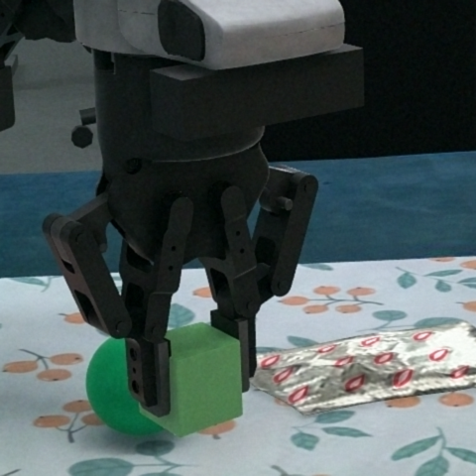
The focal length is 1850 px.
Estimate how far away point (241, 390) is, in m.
0.865
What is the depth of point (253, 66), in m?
0.751
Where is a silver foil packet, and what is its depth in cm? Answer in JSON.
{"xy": [383, 360], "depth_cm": 115.6}
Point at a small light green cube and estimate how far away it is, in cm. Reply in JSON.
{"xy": [195, 398], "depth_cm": 84.8}
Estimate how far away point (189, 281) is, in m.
1.338
